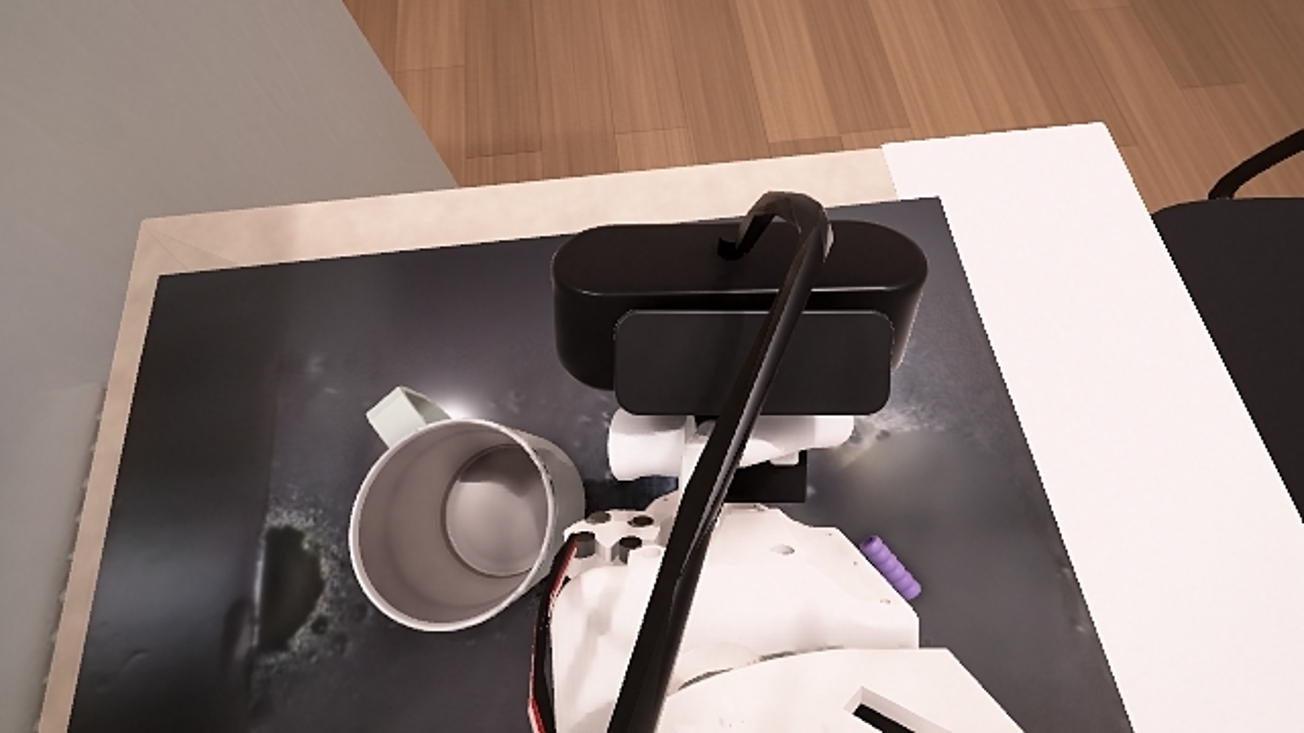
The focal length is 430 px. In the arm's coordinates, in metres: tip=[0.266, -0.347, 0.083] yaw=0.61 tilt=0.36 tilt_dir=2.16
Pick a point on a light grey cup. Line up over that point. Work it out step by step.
Light grey cup: at (432, 516)
Spot straight below the gripper: (661, 490)
Offset right in the picture: about -0.133 m
Offset up in the picture: about -0.013 m
Picture right, in the arm's axes = (cos(yaw), sin(yaw)) = (cos(0.61), sin(0.61)) = (0.820, 0.573)
Picture up, in the arm's axes = (-sin(yaw), cos(yaw)) = (-0.573, 0.820)
Move = offset right * picture right + offset up * picture up = -0.133 * (0.820, 0.573) + (-0.013) * (-0.573, 0.820) = (-0.102, -0.087) m
Target = tip + move = (0.266, -0.347) + (-0.102, -0.087) = (0.164, -0.434) m
Distance to move = sqrt((-0.102)^2 + (-0.087)^2) = 0.134 m
Lined up already (within 0.02 m)? 0.134 >= 0.02, so no
